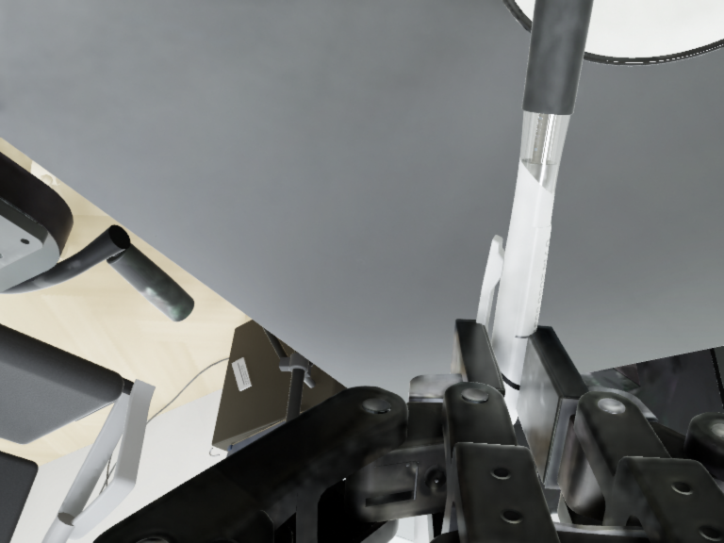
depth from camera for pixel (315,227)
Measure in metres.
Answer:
about 0.411 m
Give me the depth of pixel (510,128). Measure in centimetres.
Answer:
about 33.7 cm
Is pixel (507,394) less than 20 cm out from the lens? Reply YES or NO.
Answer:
YES
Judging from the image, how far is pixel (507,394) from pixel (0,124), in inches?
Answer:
about 12.5 in
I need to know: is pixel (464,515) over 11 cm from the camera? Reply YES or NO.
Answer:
NO
